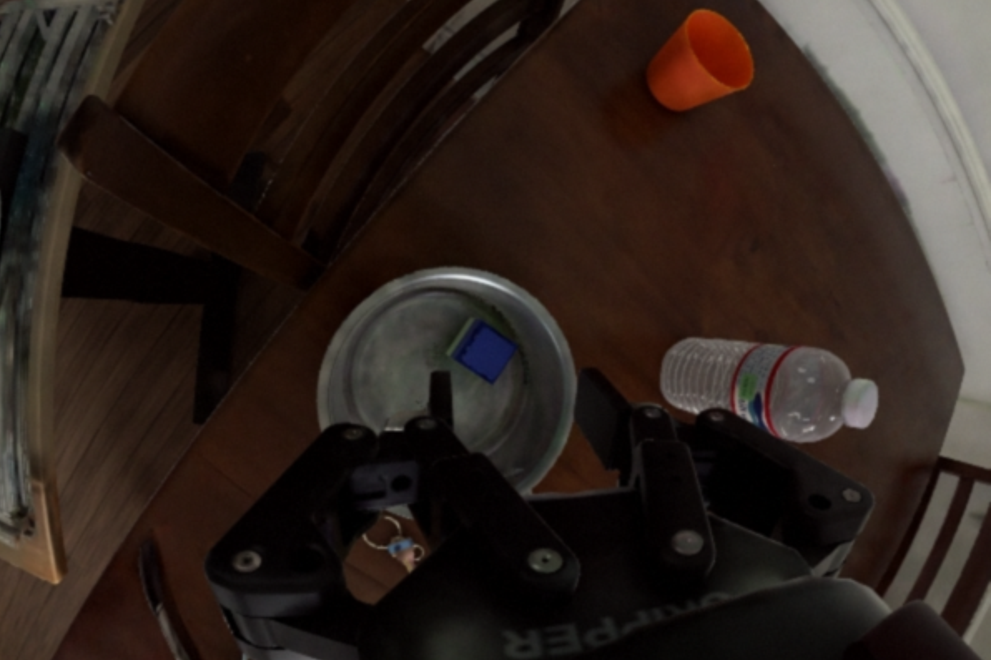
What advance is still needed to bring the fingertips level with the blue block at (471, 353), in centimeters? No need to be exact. about 13 centimeters
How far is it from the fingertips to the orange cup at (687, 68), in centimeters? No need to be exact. about 31 centimeters
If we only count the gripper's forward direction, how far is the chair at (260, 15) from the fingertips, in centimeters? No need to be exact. about 6 centimeters
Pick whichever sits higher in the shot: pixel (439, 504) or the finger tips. the finger tips
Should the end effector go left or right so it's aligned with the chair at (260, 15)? left
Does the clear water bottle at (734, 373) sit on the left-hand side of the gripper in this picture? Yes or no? no
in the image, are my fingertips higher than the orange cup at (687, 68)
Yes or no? no
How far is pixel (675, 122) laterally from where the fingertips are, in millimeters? 201 millimeters right
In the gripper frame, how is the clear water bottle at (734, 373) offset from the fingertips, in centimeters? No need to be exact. 18 centimeters right, then 5 centimeters down, then 10 centimeters forward
